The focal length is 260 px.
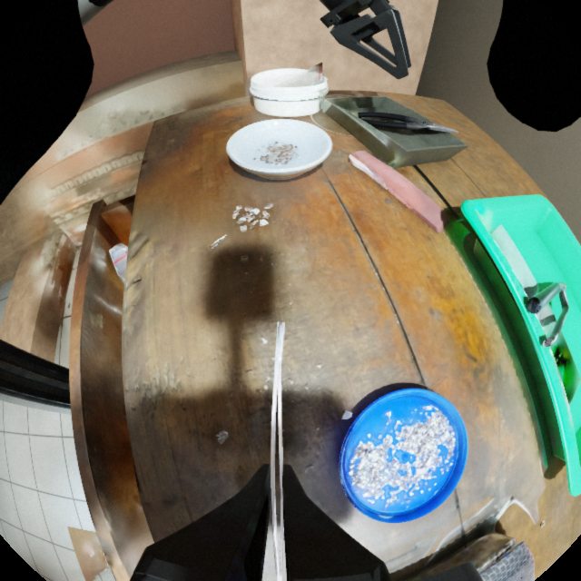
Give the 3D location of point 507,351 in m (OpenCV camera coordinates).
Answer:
(0.171, 0.048, 0.152)

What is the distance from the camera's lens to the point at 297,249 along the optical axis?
19.2cm

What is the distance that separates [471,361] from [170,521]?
227 millimetres

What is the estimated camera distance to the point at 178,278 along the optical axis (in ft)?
0.593

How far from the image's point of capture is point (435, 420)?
0.131 meters

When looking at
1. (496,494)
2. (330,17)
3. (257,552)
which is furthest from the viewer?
(330,17)

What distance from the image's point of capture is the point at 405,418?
13.4 cm

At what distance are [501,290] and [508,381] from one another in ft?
0.243

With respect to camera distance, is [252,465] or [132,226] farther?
[132,226]

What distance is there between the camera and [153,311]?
0.168 metres

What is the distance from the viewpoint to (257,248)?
0.192 m

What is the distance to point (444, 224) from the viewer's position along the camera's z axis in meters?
0.202

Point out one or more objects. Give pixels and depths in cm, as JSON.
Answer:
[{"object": "pink slab", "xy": [403, 192], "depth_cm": 21.6}, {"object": "white bowl", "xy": [247, 141], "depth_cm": 23.7}, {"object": "white plastic tub", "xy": [295, 97], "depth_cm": 26.3}, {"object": "blue lid tray", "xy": [400, 509], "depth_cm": 10.7}]

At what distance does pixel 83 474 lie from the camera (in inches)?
5.82

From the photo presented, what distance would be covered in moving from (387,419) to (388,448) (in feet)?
0.057

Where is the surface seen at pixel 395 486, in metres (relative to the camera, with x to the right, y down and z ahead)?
(0.061, 0.114, 0.114)

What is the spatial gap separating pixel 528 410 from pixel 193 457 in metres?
0.244

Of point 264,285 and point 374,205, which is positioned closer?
point 264,285
